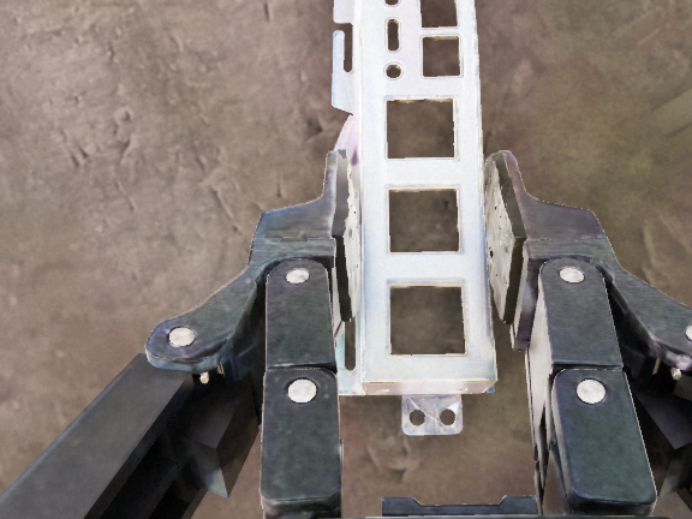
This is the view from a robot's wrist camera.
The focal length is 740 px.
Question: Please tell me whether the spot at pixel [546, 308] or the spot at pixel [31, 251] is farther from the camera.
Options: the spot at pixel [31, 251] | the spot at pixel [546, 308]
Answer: the spot at pixel [31, 251]

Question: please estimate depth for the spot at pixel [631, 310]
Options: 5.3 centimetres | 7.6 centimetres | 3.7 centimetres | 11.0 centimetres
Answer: 11.0 centimetres

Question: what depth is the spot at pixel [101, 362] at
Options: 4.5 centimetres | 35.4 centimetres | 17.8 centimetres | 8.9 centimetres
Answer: 17.8 centimetres

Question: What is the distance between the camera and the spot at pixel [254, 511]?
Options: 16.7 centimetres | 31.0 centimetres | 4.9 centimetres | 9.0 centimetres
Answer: 16.7 centimetres

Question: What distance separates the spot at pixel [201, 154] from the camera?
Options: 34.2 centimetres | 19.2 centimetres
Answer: 19.2 centimetres

